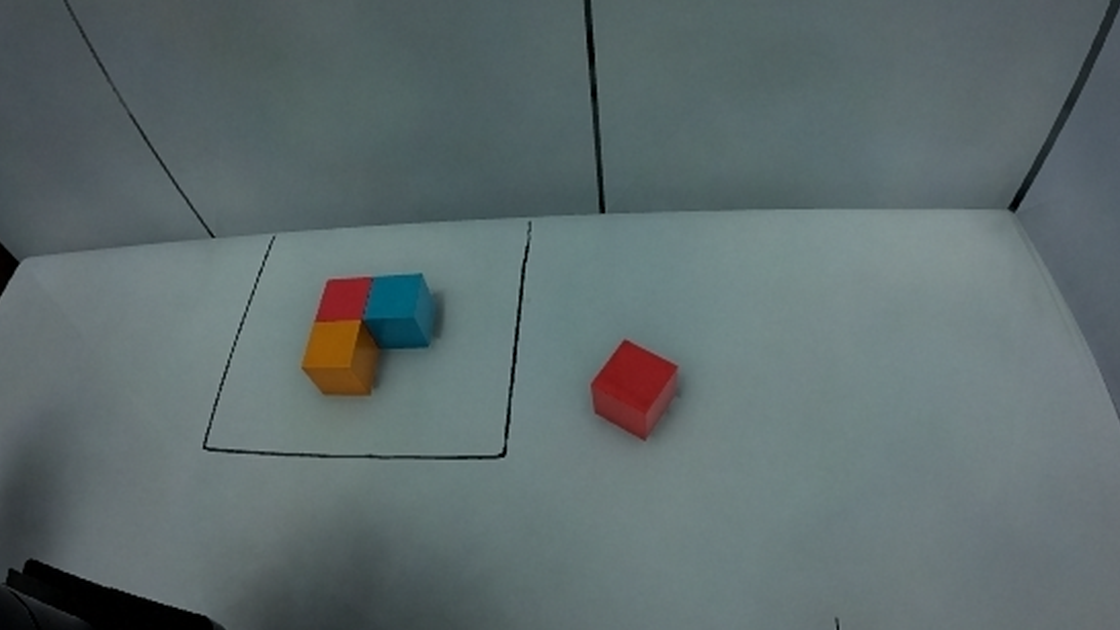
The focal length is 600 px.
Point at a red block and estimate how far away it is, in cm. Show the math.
Position in the image: (624, 378)
Edges: (613, 423), (653, 353)
Size in pixels = √((653 − 613)² + (423 − 353)²) = 81 px
Physical size ≈ 5.3 cm
Distance from the camera = focal length × physical size ÷ size in pixels = 600 × 5.3 ÷ 81 = 39.3 cm
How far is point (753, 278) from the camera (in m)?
0.463
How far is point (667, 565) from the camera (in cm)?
33.1
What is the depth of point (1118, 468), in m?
0.325
